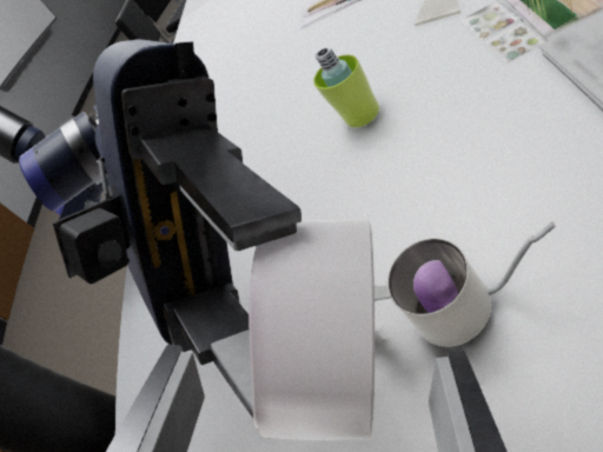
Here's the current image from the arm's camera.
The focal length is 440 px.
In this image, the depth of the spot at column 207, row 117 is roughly 6.7 inches.
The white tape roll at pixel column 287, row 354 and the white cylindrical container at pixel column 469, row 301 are 11.4 inches apart.
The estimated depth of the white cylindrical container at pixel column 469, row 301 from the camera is 13.6 inches.
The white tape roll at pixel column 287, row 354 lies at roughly 3.8 inches from the camera.
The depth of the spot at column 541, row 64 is 19.7 inches.
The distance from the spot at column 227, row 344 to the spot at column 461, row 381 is 4.1 inches.
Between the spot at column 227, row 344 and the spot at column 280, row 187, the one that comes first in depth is the spot at column 227, row 344.
